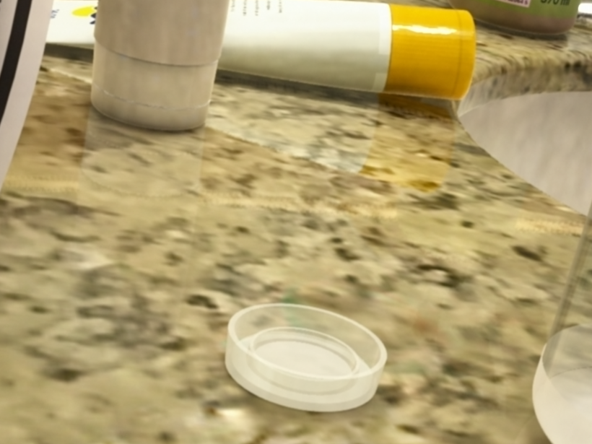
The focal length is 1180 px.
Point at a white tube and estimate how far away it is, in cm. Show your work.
Location: (359, 37)
Opposite edges: (343, 88), (351, 1)
Size in the image = √((351 − 343)² + (88 − 1)²) = 87 px
True size ≈ 3.1 cm
Depth = focal length × true size / size in the image = 1180 × 3.1 / 87 = 42.0 cm
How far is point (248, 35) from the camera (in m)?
0.402
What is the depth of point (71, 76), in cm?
38.0
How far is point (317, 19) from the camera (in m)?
0.408
